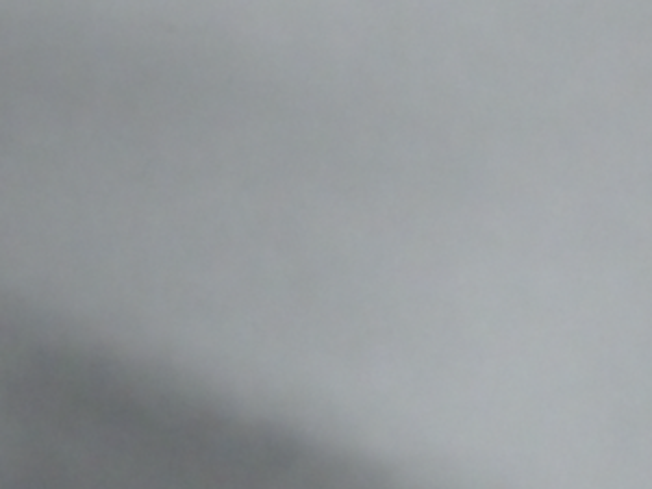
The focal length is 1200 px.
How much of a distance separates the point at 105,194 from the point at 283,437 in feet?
0.139

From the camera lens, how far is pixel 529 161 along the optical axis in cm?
16.7

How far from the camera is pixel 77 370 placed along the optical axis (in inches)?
6.63

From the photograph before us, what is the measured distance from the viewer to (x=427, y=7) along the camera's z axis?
0.169m

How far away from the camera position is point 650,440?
0.163 m

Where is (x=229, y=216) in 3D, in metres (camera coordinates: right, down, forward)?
(-0.014, -0.004, 0.169)

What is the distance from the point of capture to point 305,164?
0.553 ft

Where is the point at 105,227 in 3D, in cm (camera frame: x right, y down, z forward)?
(-3.1, -0.2, 17.0)

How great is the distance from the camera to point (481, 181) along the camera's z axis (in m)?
0.167

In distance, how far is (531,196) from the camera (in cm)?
16.6

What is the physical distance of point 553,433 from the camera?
0.164m

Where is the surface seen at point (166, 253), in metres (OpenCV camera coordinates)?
(-0.022, 0.001, 0.169)

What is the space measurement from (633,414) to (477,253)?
1.20 inches

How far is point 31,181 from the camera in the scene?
17.1cm
